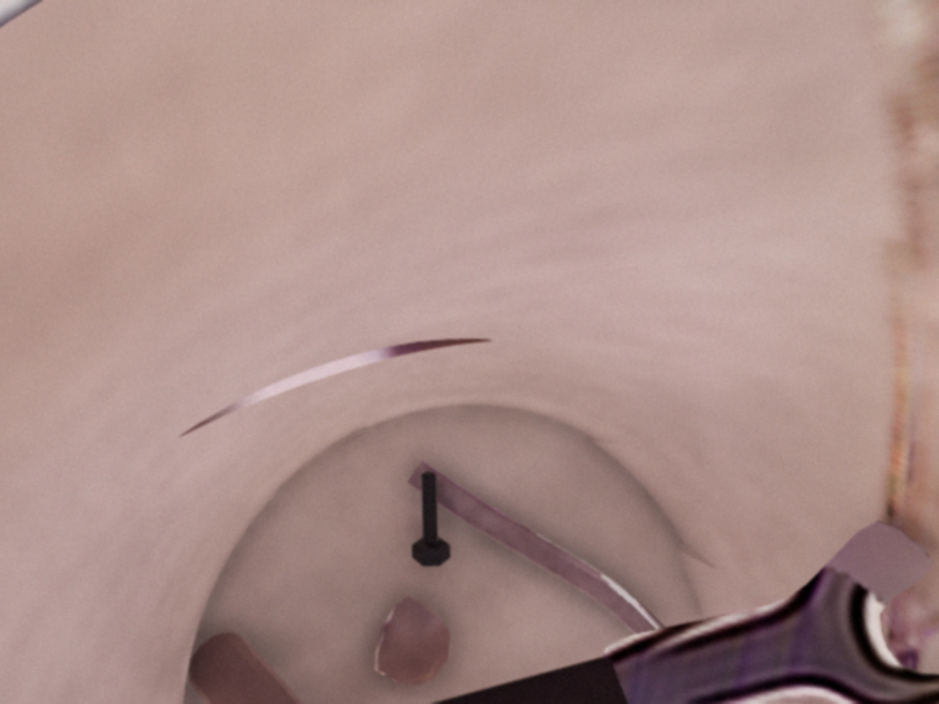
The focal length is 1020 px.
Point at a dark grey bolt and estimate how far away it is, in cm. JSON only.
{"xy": [433, 555], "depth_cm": 38.8}
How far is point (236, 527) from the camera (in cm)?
39.1
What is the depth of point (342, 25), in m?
0.111
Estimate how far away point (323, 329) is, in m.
0.234
